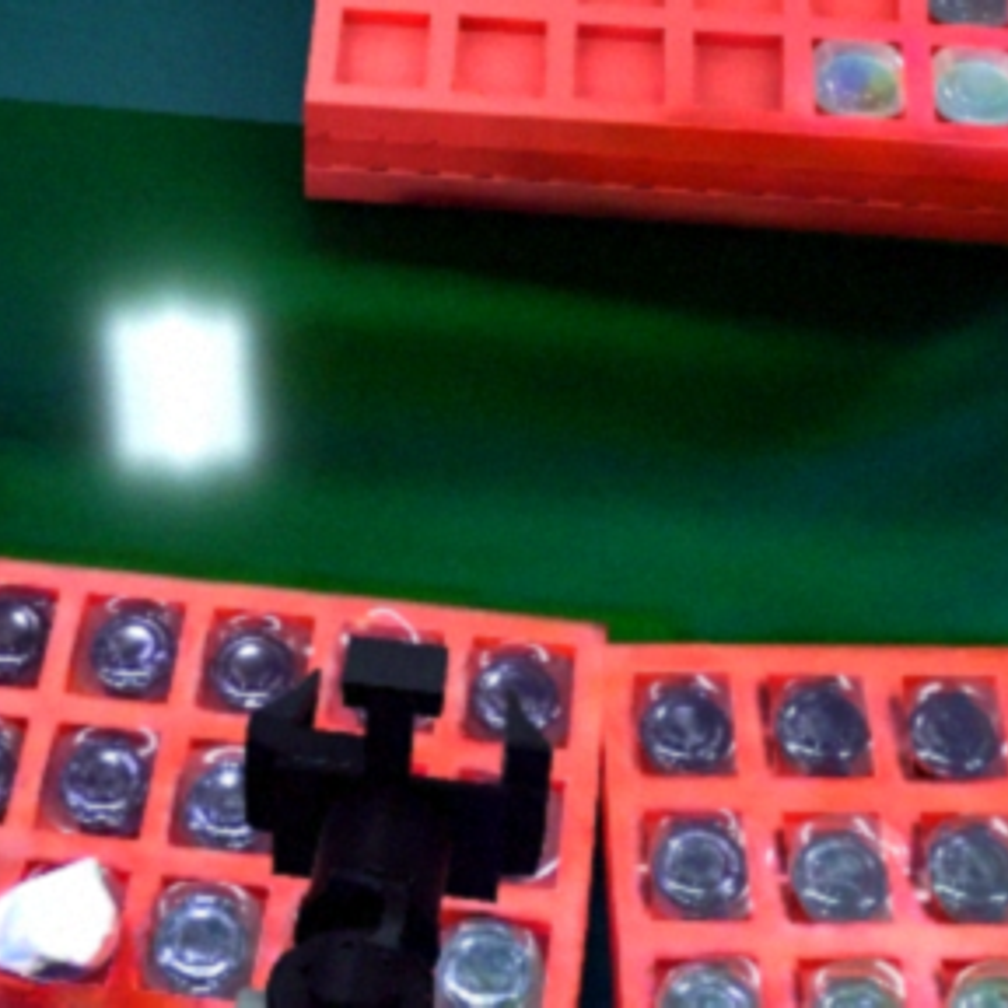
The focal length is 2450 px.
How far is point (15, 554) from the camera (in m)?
1.40
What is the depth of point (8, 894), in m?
1.24
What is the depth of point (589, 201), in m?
1.52
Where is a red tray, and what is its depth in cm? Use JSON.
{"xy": [624, 810], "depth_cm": 127.3}
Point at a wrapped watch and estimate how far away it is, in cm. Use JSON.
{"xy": [691, 855], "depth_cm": 125.8}
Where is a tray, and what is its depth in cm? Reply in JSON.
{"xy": [642, 75], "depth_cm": 150.1}
